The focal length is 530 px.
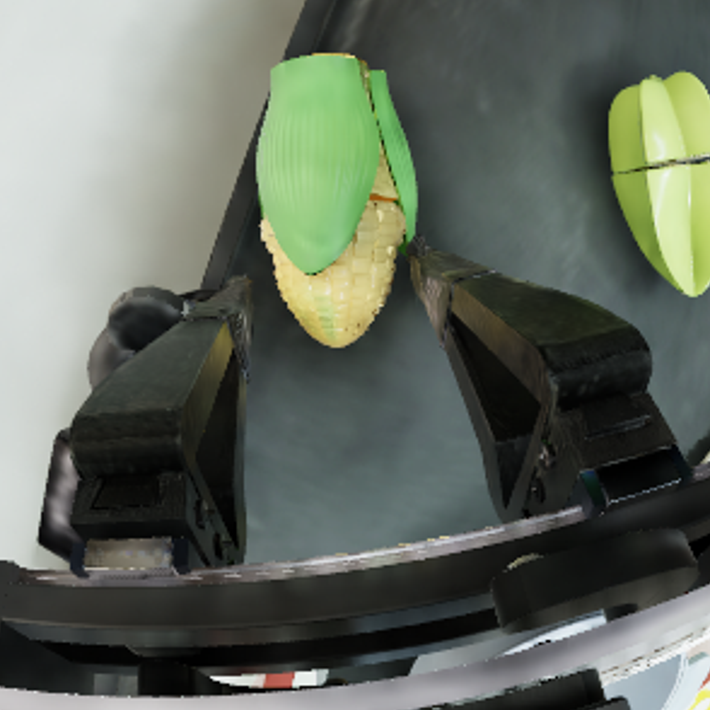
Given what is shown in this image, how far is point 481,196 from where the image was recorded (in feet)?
0.566

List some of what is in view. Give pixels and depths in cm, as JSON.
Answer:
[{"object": "yellow corn", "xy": [336, 305], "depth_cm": 13.7}, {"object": "green husk", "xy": [317, 136], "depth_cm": 12.0}, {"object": "green toy", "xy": [684, 235], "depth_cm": 15.3}]

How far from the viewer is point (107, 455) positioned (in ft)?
0.248

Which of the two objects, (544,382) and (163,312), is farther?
(163,312)

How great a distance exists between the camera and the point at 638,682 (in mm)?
185

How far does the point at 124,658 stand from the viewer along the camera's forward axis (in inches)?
3.04

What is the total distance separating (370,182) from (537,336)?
0.062 m

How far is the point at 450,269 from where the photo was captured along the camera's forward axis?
0.417ft

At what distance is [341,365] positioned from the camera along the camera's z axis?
179mm

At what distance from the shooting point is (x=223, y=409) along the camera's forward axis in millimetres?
121

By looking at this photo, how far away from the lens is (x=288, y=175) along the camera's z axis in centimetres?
12.3

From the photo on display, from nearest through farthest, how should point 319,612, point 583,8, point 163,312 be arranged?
point 319,612 < point 163,312 < point 583,8

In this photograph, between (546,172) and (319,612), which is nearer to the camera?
(319,612)

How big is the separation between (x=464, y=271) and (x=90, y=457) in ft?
0.299

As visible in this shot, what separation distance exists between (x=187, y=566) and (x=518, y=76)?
0.183 meters

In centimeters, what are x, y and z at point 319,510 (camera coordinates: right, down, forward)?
(-1.2, 5.8, 18.8)

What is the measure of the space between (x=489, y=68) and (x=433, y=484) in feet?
0.498

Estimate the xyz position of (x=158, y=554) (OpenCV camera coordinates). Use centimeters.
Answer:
(-2.8, 2.9, 6.8)
